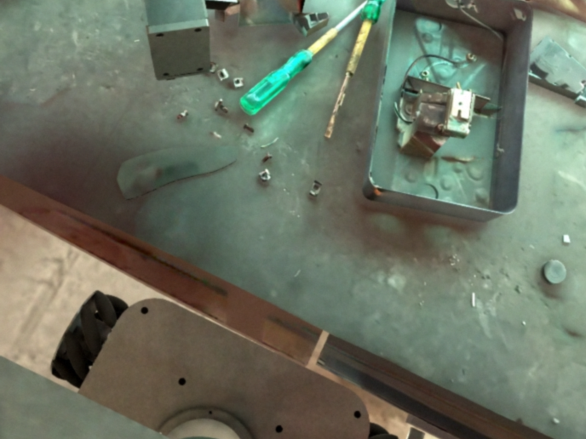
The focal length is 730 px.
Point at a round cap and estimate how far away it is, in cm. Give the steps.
Location: (552, 276)
Edges: (540, 276), (564, 268)
Size in pixels = √((564 - 540)² + (276 - 268)²) = 25 px
Real size ≈ 2.4 cm
Depth = focal length · real size / size in pixels = 730 · 2.4 / 25 = 70.1 cm
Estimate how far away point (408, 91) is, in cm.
73.7
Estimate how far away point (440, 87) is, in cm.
71.7
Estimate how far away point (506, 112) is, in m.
0.729
